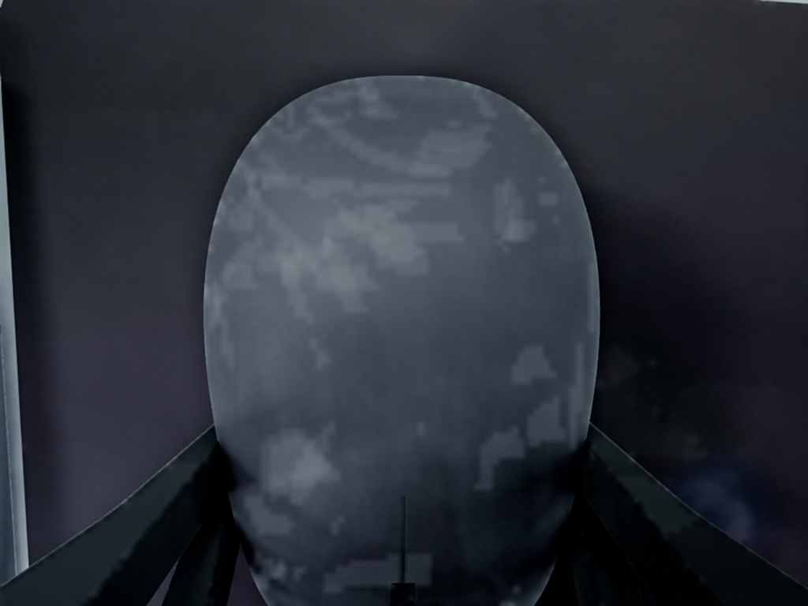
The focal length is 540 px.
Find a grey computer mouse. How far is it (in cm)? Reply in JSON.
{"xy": [339, 363], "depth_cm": 7.7}
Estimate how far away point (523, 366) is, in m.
0.08
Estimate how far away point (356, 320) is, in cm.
7.6
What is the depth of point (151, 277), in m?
0.12
